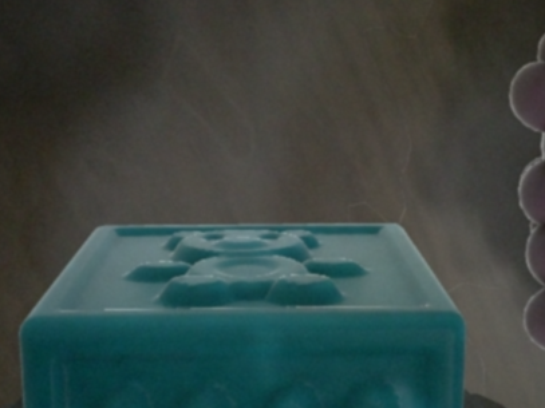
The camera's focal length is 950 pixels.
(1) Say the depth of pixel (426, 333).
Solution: The camera is 114 millimeters from pixel (426, 333).
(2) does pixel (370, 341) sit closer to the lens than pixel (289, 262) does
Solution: Yep.
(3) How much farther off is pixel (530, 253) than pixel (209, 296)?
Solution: About 108 millimeters.
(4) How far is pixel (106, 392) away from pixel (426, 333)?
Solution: Around 39 millimeters, point to point.
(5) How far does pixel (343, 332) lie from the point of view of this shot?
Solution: The camera is 114 millimeters from pixel (343, 332).
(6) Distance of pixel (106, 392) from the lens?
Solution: Pixel (106, 392) sits about 115 millimeters away.
